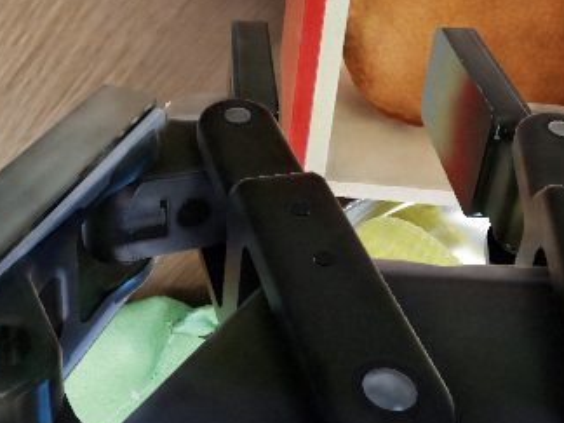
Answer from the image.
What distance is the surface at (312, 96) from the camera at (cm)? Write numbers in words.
Twenty-one centimetres.
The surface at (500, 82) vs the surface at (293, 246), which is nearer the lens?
The surface at (293, 246).
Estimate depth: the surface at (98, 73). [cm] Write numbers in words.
Thirty centimetres.
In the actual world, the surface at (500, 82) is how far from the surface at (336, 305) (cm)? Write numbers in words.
Seven centimetres.
